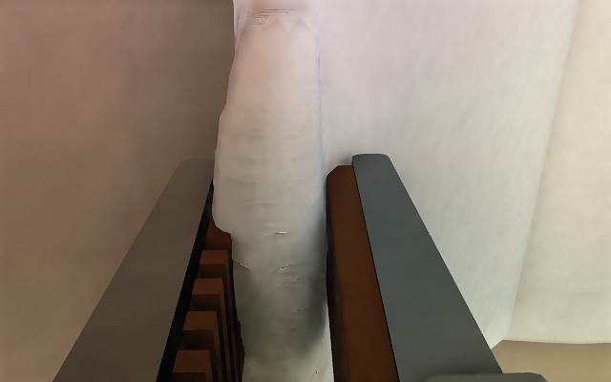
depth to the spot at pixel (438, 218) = 98 mm
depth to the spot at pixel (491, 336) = 142 mm
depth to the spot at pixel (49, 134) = 131 mm
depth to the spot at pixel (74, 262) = 145 mm
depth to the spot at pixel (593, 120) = 121 mm
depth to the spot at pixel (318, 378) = 80 mm
